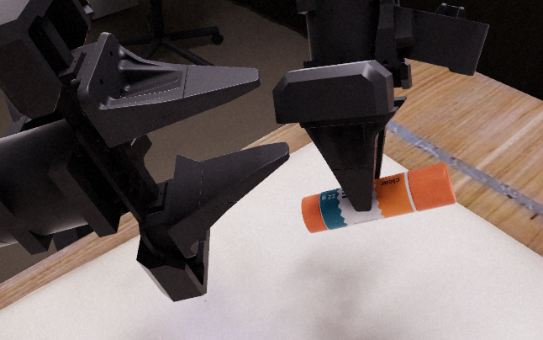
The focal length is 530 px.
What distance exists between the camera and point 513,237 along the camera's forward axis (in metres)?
0.57

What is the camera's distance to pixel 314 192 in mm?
590

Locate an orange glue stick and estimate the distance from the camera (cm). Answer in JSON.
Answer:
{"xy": [325, 214], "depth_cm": 37.6}

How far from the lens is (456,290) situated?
498mm

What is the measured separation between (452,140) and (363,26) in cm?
40.8

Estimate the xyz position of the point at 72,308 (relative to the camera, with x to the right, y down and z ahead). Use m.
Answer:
(-0.175, 0.122, 0.469)

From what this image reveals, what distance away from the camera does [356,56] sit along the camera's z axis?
0.33 meters

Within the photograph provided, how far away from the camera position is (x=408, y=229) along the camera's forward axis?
554 millimetres

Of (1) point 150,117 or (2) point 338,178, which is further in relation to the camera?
(2) point 338,178

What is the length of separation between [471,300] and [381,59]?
0.895 feet

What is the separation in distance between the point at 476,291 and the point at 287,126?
31.6cm

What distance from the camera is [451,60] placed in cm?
32.1

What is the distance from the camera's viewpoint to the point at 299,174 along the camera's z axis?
61.1 centimetres

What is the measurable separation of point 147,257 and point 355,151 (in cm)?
14.6

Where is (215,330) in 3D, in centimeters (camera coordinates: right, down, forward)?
(-4.8, 13.7, 45.8)

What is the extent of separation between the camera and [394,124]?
2.349 ft

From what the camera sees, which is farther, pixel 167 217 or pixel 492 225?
pixel 492 225

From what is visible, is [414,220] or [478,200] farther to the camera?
[478,200]
